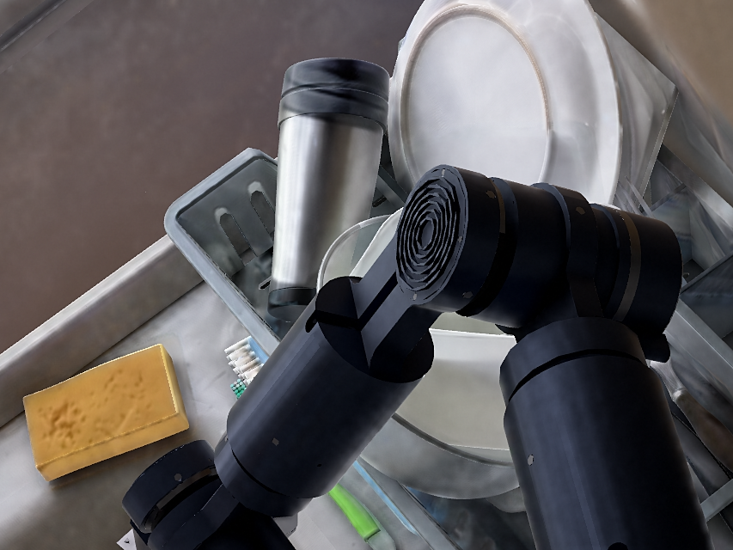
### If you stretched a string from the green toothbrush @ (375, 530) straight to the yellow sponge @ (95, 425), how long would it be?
0.24 metres.

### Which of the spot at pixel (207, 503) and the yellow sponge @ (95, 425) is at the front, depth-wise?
The spot at pixel (207, 503).

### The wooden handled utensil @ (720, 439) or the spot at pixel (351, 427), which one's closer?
The spot at pixel (351, 427).

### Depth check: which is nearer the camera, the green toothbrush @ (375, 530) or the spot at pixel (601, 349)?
The spot at pixel (601, 349).

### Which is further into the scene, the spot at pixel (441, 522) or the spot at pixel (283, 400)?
The spot at pixel (441, 522).

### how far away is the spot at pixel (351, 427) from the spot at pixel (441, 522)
0.40 metres.

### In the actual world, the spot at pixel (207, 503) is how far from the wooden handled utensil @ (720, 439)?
0.42 metres.

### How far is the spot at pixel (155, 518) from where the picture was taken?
1.52 metres.

